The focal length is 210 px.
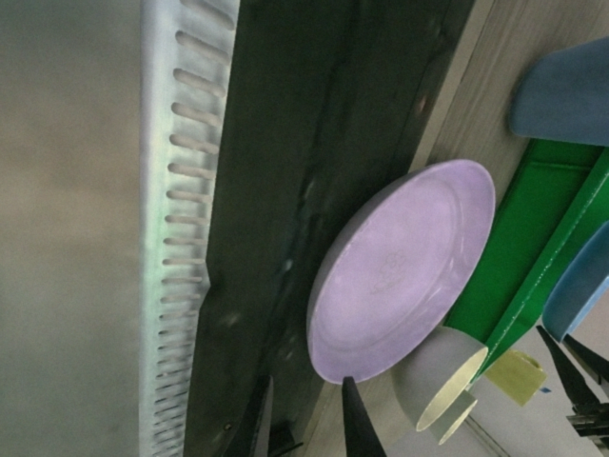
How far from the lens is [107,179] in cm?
7.6

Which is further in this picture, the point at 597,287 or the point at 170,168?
the point at 597,287

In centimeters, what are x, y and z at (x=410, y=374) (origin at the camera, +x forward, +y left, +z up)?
(21.3, -11.0, -15.1)

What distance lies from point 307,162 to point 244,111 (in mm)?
38

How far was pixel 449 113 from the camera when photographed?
150 millimetres

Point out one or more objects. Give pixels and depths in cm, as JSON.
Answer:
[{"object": "purple plate", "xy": [366, 280], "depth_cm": 17.3}, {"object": "light green mug", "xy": [521, 389], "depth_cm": 40.2}, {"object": "blue plate", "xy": [570, 306], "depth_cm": 22.4}, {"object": "cream white bowl", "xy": [436, 387], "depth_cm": 19.3}]

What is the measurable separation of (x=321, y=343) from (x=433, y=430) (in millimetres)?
463

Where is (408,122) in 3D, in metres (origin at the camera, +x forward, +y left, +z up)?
(0.150, -0.076, 0.077)

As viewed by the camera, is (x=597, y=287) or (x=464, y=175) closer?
(x=464, y=175)

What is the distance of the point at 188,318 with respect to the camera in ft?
0.38

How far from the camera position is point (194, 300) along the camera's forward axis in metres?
0.11

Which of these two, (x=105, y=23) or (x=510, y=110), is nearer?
(x=105, y=23)

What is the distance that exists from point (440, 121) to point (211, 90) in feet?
0.51

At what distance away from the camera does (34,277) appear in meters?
0.08

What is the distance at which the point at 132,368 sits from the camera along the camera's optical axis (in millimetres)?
110

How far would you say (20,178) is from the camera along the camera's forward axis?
66mm

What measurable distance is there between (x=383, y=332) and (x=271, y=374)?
4.87 inches

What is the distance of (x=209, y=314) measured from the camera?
11.6cm
